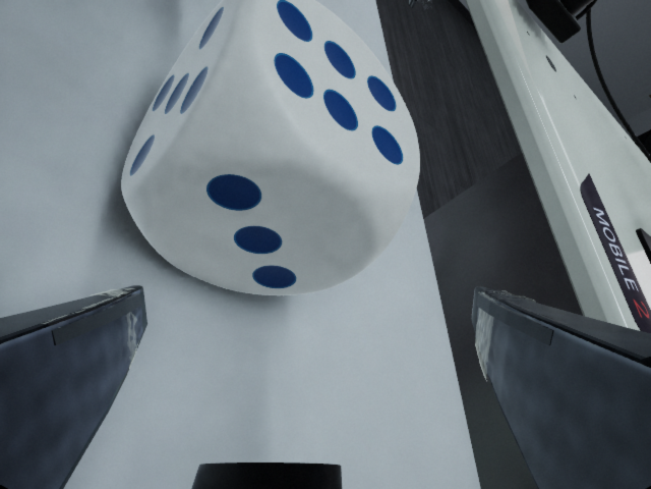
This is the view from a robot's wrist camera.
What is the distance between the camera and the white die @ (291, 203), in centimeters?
Roughly 13.9 centimeters.
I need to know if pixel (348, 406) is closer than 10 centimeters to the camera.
No.
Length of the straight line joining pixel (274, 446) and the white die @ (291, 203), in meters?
0.095 meters
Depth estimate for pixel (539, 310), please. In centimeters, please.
Approximately 9.5 centimeters.
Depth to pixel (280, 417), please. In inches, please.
Roughly 7.2 inches from the viewpoint.
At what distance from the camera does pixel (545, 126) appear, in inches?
Its depth is about 14.0 inches.
